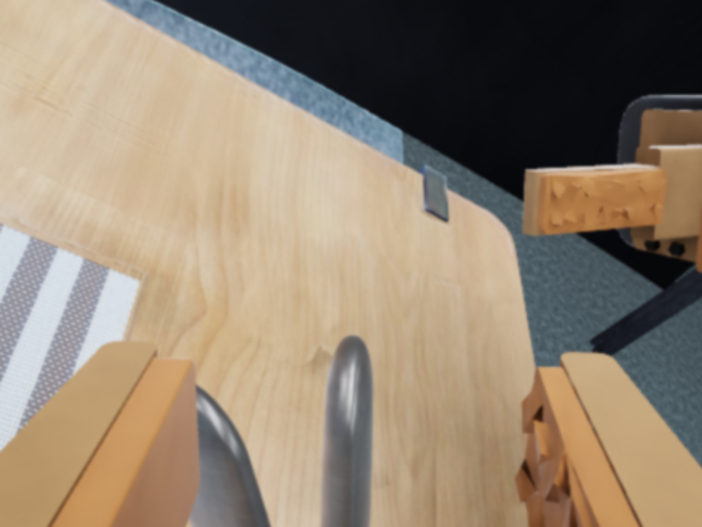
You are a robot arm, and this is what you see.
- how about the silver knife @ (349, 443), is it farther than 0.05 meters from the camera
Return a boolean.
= true
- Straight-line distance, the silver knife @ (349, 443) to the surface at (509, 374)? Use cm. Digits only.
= 39.3
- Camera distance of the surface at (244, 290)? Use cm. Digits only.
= 38.8
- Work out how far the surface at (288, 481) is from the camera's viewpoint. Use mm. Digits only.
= 340
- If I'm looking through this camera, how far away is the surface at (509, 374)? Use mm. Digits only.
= 472
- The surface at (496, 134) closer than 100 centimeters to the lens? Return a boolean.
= false
